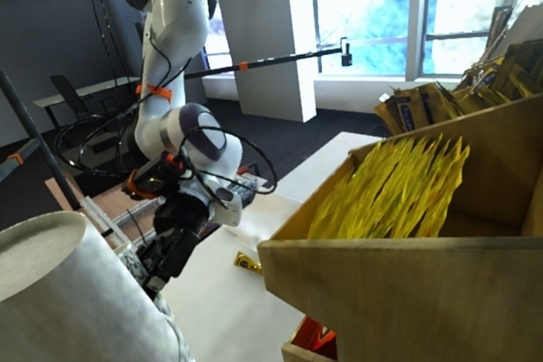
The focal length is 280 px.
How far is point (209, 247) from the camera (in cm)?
64.9
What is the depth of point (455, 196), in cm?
25.2
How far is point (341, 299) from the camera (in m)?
0.17
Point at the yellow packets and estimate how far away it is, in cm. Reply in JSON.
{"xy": [352, 210], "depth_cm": 17.9}
